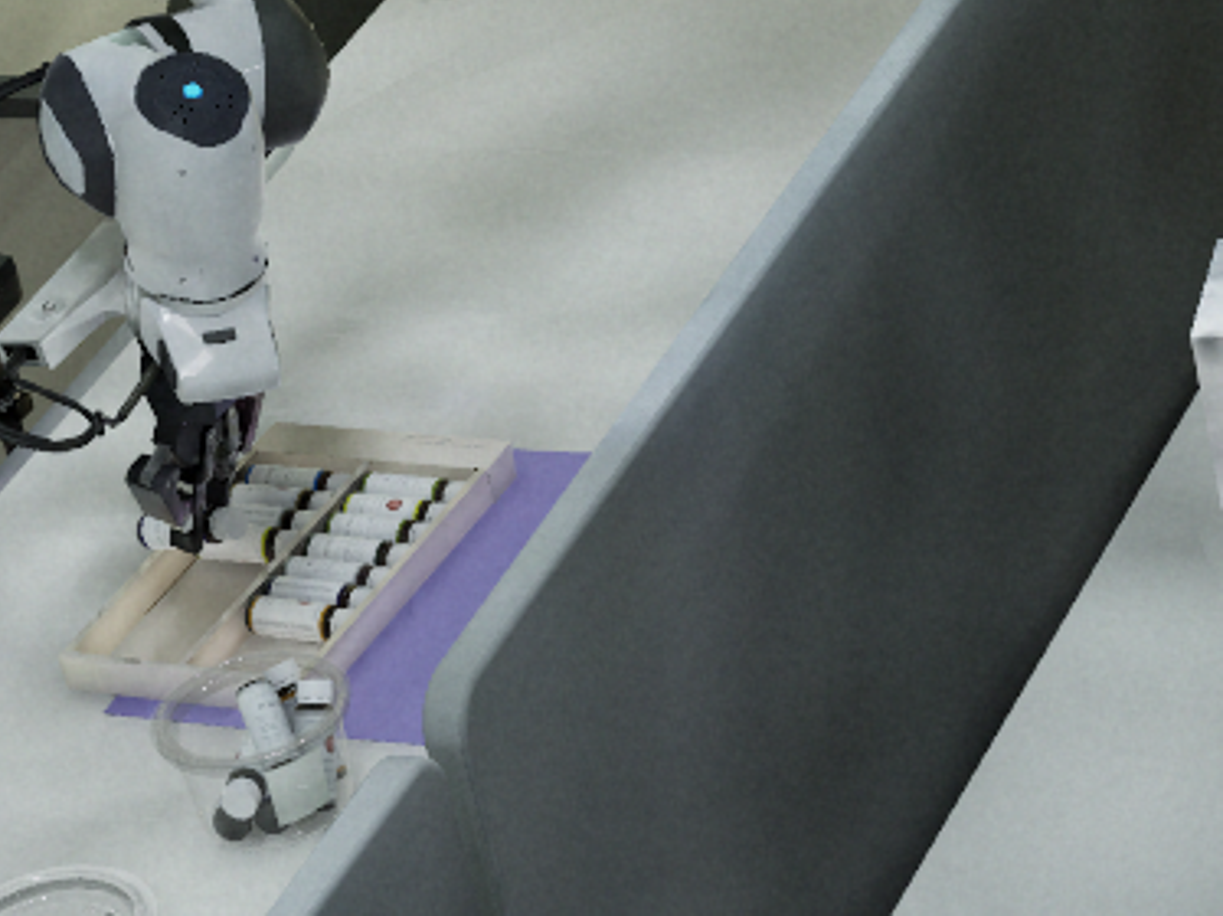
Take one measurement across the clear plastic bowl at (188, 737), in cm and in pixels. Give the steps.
Real size ≈ 10.4 cm
Edges: (180, 777), (342, 723)
Apparent size = sqrt((342 - 180)^2 + (777 - 723)^2) = 171 px
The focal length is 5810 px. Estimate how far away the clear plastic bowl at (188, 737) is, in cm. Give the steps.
Distance from the camera = focal length * real size / apparent size = 5810 * 10.4 / 171 = 353.4 cm
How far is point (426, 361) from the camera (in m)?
3.96
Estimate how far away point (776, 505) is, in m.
3.13
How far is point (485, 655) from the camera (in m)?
2.83
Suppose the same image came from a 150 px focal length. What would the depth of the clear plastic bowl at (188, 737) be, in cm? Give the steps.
Distance from the camera = focal length * real size / apparent size = 150 * 10.4 / 171 = 9.1 cm
